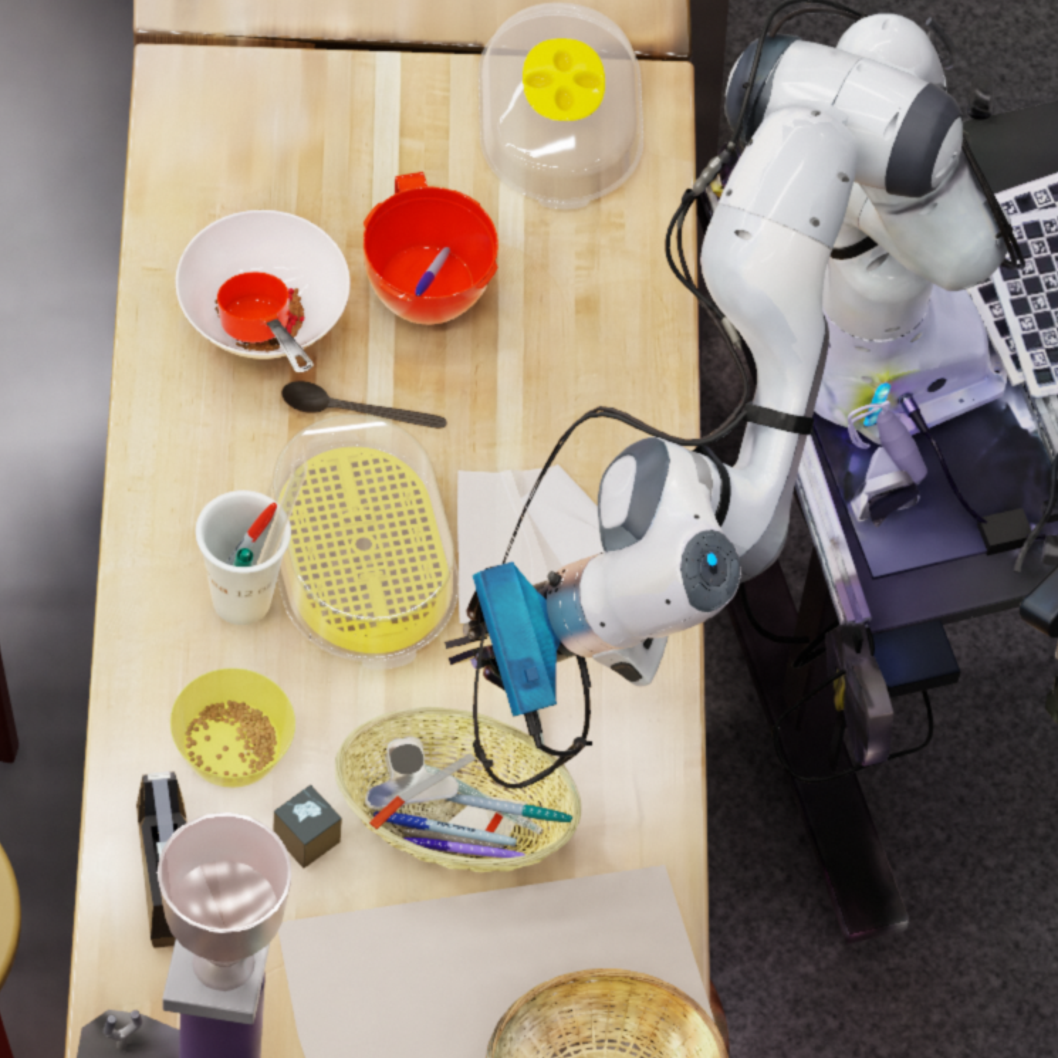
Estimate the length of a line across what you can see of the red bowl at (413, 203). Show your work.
Actual size ≈ 14.4 cm
Opposite edges: (369, 212), (484, 289)
Apparent size = √((484 − 369)² + (289 − 212)²) = 138 px
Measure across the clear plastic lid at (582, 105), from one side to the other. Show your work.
Actual size ≈ 17.1 cm
Opposite edges: (478, 105), (641, 105)
Apparent size = 641 − 478 = 163 px
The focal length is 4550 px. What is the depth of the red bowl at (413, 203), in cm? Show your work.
Depth = focal length × actual size ÷ apparent size = 4550 × 14.4 ÷ 138 = 474.8 cm
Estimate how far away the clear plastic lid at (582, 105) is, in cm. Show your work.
Depth = focal length × actual size ÷ apparent size = 4550 × 17.1 ÷ 163 = 477.3 cm
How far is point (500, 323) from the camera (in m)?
4.64
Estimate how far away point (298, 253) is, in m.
4.63
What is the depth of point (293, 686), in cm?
443.1
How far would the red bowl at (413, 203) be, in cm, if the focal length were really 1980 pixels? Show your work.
Depth = focal length × actual size ÷ apparent size = 1980 × 14.4 ÷ 138 = 206.6 cm
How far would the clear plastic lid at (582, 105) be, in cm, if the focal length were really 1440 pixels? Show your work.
Depth = focal length × actual size ÷ apparent size = 1440 × 17.1 ÷ 163 = 151.1 cm
